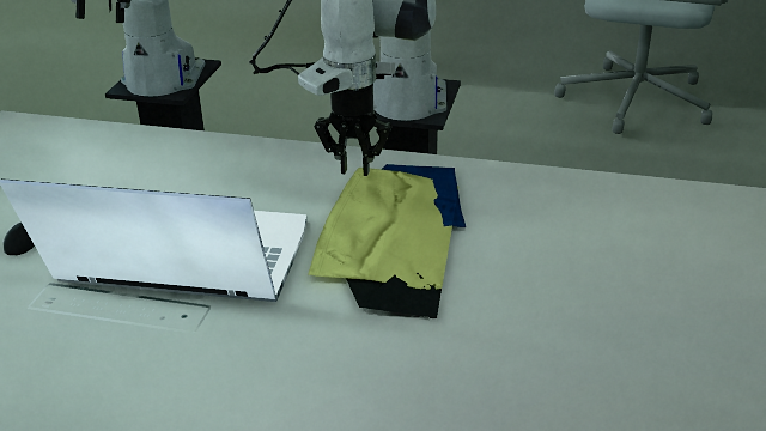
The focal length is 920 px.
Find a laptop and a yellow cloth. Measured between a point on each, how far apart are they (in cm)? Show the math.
Laptop: pixel (238, 266), depth: about 144.9 cm
Yellow cloth: pixel (388, 216), depth: about 169.4 cm
Offset in the image plane: about 25.0 cm
Depth offset = 169.4 - 144.9 = 24.5 cm
Total distance = sqrt(offset in the image plane^2 + depth offset^2) = sqrt(25.0^2 + 24.5^2) = 35.0 cm
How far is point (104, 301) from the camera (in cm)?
153.0
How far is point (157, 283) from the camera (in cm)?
152.4
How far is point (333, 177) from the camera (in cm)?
185.1
